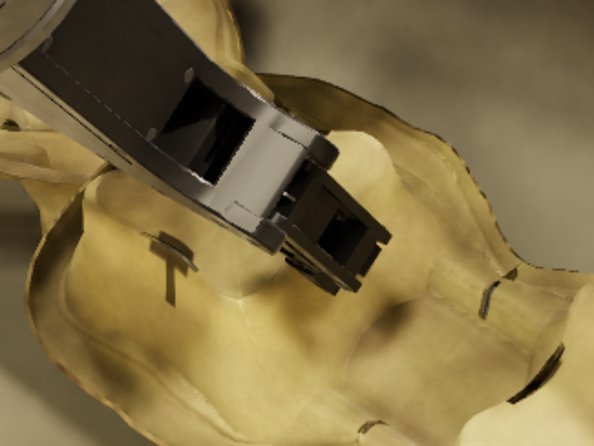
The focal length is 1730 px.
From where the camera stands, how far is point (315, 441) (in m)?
0.409

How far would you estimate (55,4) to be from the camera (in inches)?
10.63

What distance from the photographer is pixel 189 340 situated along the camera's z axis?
41.7cm

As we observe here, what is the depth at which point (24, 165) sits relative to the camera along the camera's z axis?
80.8 centimetres

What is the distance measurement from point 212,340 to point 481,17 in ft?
1.109

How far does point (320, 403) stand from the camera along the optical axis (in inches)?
16.05

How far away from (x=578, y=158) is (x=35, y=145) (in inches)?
12.12

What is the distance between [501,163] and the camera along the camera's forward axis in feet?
2.325

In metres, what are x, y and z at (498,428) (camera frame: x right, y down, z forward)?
(0.042, 0.043, 0.365)

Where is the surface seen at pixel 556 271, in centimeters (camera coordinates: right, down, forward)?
(6.3, 1.2, 42.5)

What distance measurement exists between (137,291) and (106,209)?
0.94 inches

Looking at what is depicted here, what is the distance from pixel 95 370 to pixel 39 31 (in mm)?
177

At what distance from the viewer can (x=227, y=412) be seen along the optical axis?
41.6cm

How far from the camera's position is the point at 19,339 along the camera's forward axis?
690 mm

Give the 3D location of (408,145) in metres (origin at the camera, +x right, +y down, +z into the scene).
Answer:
(0.029, -0.020, 0.458)

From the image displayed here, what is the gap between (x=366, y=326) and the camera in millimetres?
427
